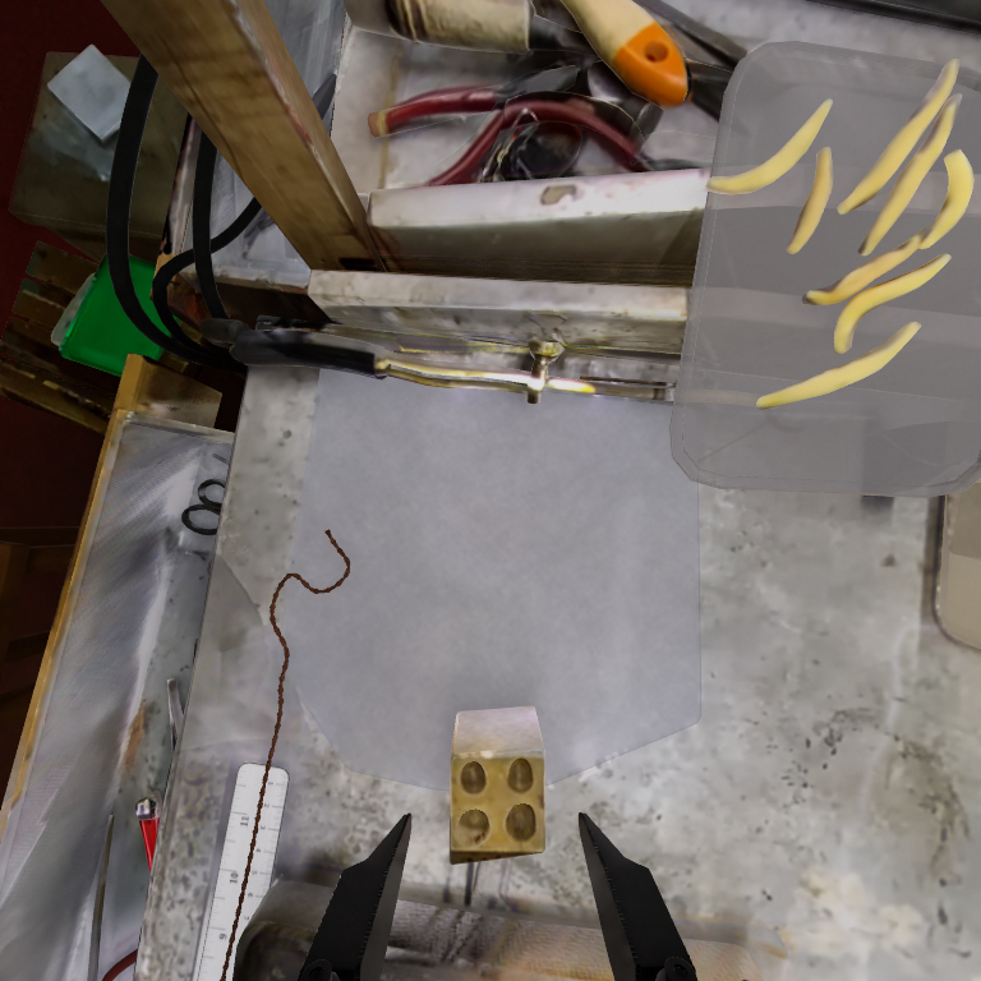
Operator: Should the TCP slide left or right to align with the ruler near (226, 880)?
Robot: left
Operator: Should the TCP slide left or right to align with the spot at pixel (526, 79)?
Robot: right
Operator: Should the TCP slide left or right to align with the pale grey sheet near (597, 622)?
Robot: right
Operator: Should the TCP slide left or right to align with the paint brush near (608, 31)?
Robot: right
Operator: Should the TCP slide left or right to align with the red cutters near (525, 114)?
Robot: right
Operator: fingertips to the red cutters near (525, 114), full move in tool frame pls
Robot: 1.6 cm right, 30.9 cm up and 2.4 cm forward
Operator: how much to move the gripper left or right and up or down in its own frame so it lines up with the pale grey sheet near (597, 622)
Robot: 5.1 cm right and 6.0 cm up
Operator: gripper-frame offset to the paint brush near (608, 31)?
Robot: 5.5 cm right, 34.4 cm up and 1.6 cm forward
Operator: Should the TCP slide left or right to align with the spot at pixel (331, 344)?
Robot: left
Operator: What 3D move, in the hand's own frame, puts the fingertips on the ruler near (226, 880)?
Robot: 12.6 cm left, 5.9 cm down and 4.6 cm forward
